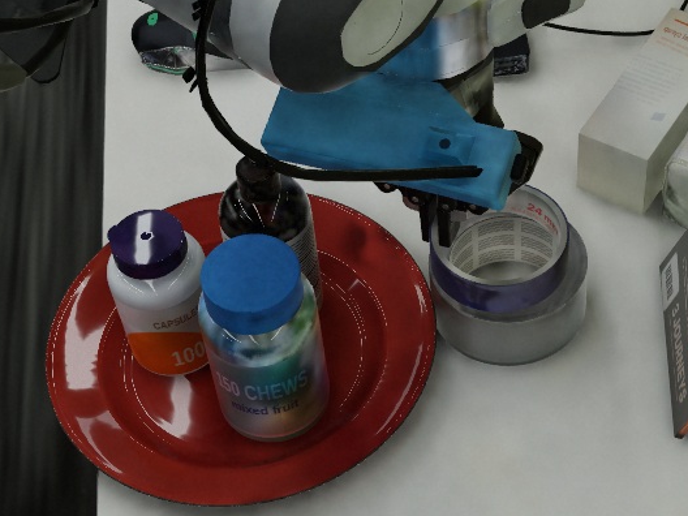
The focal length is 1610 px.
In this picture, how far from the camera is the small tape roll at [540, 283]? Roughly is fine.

98 centimeters.

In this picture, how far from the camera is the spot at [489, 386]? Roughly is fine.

105 centimeters.

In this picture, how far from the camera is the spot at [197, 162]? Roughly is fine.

120 centimeters.

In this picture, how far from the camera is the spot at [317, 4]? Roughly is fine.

73 centimeters.

